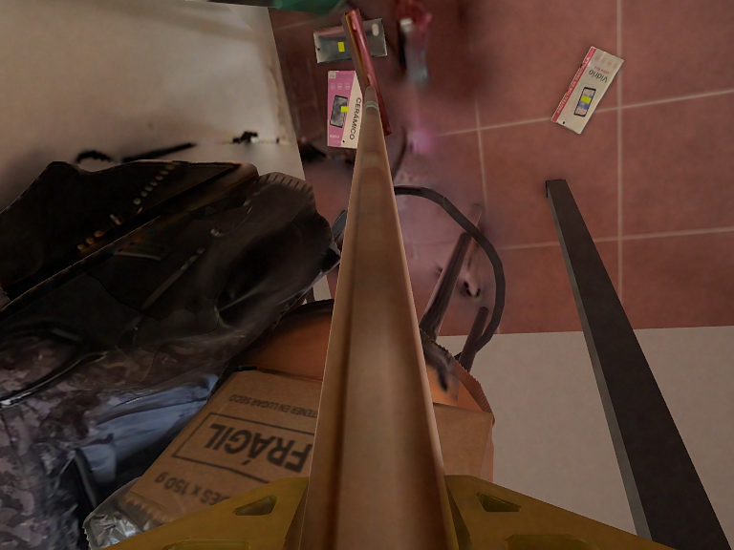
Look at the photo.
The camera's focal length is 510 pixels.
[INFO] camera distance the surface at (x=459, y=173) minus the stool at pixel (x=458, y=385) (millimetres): 609
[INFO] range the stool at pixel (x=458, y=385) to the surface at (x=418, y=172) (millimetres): 756
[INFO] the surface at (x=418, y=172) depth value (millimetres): 1322
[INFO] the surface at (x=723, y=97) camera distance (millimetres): 1099
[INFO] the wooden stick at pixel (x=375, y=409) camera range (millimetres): 87
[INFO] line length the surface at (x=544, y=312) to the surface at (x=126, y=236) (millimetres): 1106
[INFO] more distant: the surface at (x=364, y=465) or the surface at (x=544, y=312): surface at (x=544, y=312)
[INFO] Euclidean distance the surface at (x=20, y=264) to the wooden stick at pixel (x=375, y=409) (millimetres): 624
